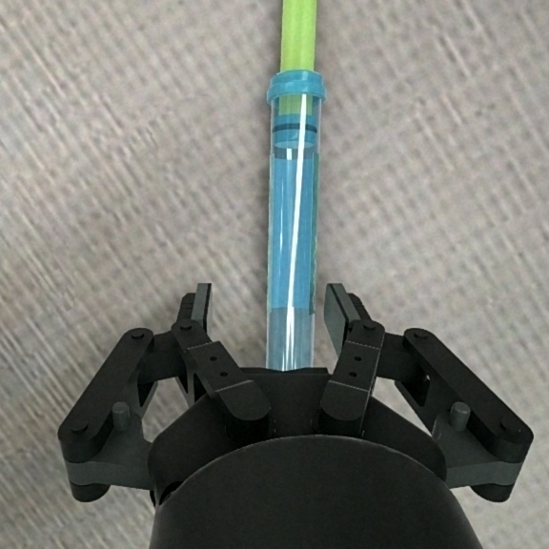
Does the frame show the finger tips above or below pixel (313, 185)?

The finger tips appear below pixel (313, 185) in the frame.

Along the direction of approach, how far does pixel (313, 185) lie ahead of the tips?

3.0 cm ahead.

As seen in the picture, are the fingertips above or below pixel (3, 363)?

The fingertips appear above pixel (3, 363) in the picture.

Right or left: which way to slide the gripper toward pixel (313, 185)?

Right, that's it.

